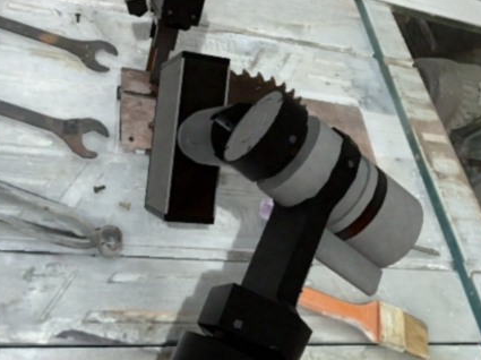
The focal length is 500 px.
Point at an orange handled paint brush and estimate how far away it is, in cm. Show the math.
Position in the image: (384, 318)
Edge pixels: (362, 332), (374, 300)
Size in the image = sqrt((374 - 362)**2 + (332 - 300)**2) = 34 px
Physical size ~ 3.9 cm
Depth = focal length * physical size / size in the image = 500 * 3.9 / 34 = 57.4 cm
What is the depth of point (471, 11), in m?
1.066
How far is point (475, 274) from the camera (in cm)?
63.3
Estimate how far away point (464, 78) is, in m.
1.189
